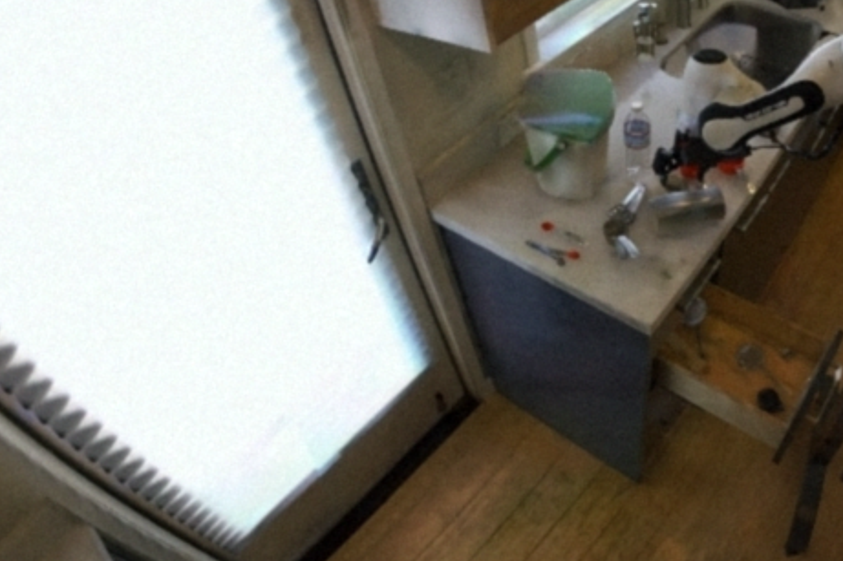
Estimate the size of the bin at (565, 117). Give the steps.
Physical span ≈ 31.3 cm
Opposite edges: (565, 69), (565, 199)
Span in pixels = 199 - 69 = 130 px
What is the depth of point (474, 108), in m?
1.483
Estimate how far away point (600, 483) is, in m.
1.834
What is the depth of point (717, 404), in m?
1.279
